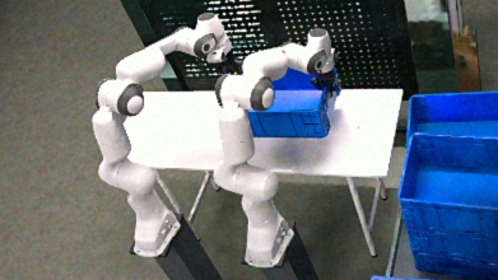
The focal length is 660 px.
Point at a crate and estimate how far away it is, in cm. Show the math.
Position in the image: (493, 167)
Edge pixels: (458, 231), (465, 134)
Span in the image = sqrt((465 - 458)^2 + (231 - 134)^2) = 97 px
Physical span ≈ 35.6 cm
Distance = focal length * physical span / span in the image = 660 * 35.6 / 97 = 242.2 cm
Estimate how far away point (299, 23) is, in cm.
325.3
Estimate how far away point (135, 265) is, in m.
3.683
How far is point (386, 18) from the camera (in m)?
3.112
